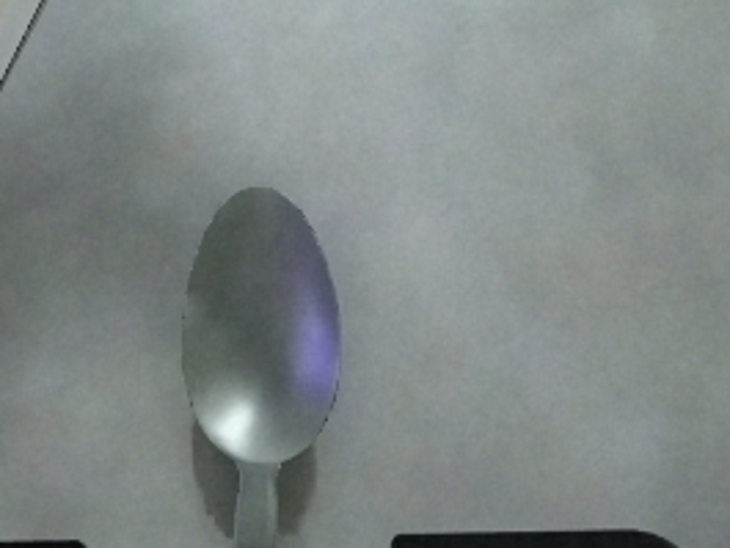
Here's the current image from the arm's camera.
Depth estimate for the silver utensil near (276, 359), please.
I'd say 0.144 metres.

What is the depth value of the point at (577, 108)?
It's about 0.185 metres away.

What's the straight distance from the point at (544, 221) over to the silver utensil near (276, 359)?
About 0.080 metres apart.

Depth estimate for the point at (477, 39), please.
Close to 0.181 metres.

